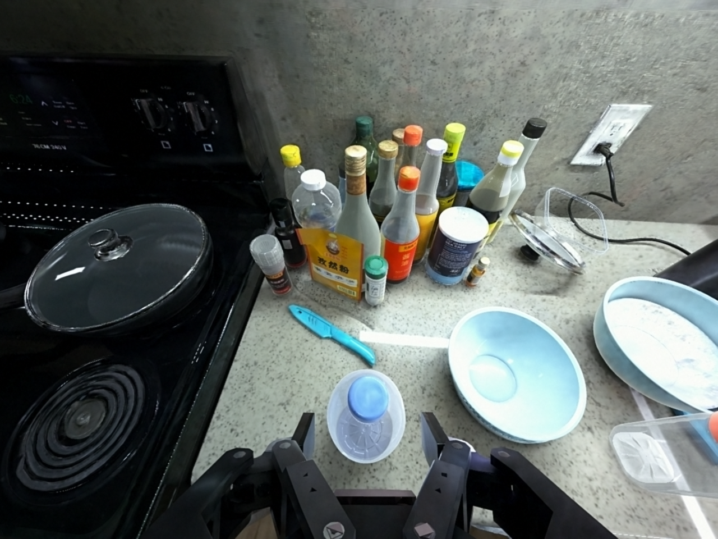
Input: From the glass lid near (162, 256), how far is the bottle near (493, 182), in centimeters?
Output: about 55.7 cm
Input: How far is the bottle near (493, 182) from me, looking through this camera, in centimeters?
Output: about 44.4 cm
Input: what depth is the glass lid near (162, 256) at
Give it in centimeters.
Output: about 42.0 cm
